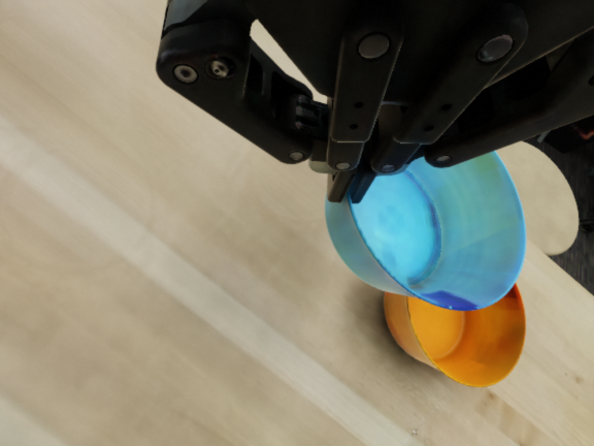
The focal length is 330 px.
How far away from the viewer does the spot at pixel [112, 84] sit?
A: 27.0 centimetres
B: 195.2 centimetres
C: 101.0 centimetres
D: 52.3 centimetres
A
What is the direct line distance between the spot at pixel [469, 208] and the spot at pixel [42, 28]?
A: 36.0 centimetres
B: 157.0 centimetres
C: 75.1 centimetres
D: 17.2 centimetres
A
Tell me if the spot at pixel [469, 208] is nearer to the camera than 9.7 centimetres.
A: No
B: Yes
A
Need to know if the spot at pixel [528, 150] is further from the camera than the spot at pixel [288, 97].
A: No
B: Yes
B
